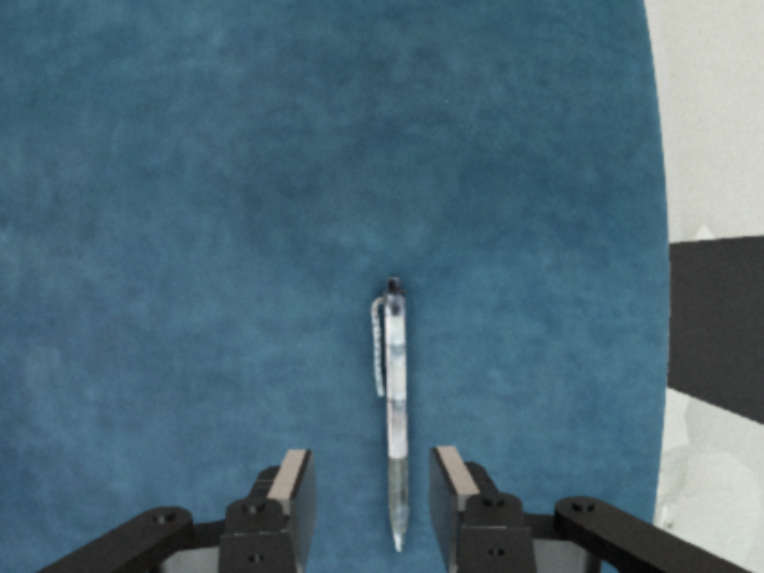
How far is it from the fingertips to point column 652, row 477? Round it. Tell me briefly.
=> 21 cm, roughly.
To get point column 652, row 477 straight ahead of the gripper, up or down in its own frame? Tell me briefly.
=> The gripper should go down.
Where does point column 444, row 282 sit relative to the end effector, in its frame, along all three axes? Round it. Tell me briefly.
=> Approximately 4 cm right, 5 cm up and 13 cm forward.
